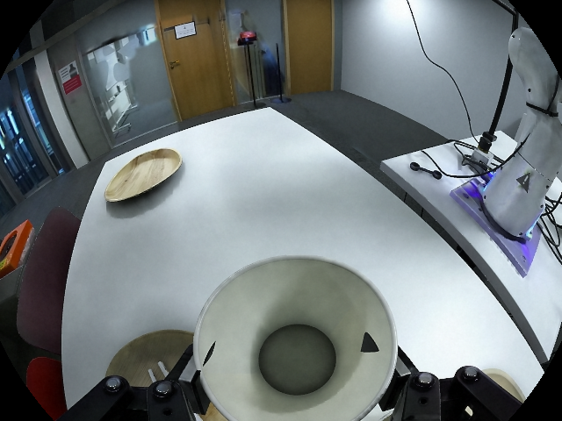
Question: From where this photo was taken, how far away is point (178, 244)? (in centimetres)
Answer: around 35.2 centimetres

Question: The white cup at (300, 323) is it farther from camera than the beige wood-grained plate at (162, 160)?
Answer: no

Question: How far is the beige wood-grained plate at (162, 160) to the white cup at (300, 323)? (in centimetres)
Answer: around 62.1 centimetres

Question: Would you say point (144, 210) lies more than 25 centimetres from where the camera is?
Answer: yes

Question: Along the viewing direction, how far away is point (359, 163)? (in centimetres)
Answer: around 181.7 centimetres

